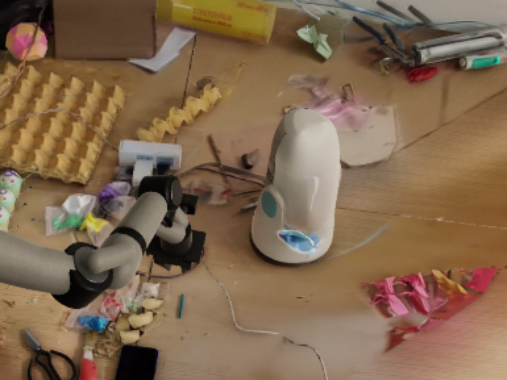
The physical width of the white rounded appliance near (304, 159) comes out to 0.5 feet.
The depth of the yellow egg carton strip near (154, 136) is 8.6 feet.
